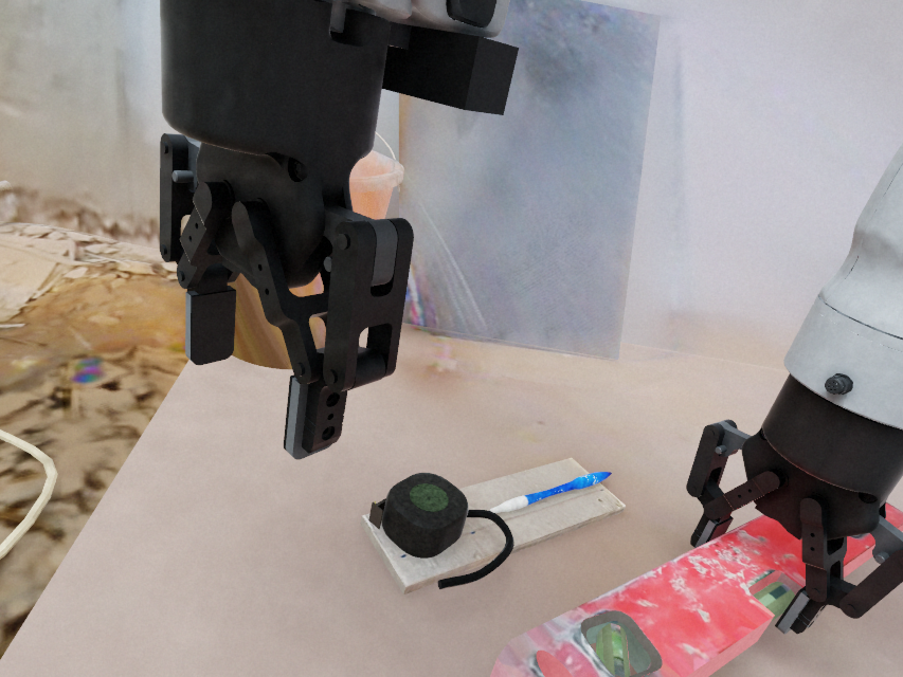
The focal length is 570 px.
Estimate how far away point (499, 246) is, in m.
0.764
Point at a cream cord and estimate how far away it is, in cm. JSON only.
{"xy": [7, 547], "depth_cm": 34.9}
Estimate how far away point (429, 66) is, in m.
0.220
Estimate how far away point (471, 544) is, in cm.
43.6
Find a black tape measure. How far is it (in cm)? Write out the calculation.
Pixel: (431, 522)
Opposite edges: (414, 556), (467, 501)
Size in pixels = sqrt((467 - 414)^2 + (556 - 501)^2) = 76 px
Real size: about 5.6 cm
Depth = focal length * real size / size in pixels = 570 * 5.6 / 76 = 42.0 cm
